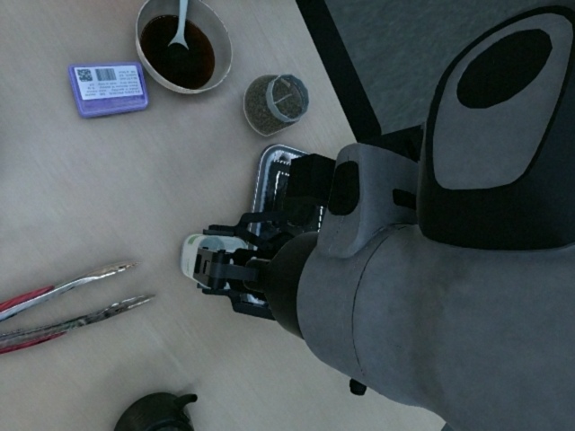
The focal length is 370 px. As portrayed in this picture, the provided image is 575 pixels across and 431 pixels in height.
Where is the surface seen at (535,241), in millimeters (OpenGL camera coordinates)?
(75, -8, -110)

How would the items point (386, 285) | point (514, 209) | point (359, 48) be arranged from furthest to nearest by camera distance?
point (359, 48)
point (386, 285)
point (514, 209)

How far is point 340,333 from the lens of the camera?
0.169 m

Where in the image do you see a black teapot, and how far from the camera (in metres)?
(170, 405), 0.450 metres

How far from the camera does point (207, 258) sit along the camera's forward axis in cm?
25.9

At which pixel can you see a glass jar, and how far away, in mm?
(261,109), 489 mm

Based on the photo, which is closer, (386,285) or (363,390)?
(386,285)

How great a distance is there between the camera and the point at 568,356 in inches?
3.75

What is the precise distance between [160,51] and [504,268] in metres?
0.470

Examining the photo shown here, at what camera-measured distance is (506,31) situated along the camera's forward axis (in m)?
0.137

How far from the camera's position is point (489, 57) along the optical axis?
138 mm

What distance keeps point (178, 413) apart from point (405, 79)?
1.780 meters

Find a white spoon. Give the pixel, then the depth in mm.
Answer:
(180, 34), 463 mm

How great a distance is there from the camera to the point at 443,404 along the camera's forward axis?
128mm

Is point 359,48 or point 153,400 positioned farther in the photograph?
point 359,48

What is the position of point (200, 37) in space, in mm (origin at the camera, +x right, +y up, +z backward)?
(-116, 239, -489)

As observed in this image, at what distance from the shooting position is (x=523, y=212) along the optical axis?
0.361 ft

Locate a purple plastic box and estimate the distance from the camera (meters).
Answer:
[103,92], 0.418 meters

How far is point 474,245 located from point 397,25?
194.7 cm

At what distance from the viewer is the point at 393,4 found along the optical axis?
5.772ft

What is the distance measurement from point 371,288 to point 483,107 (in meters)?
0.083
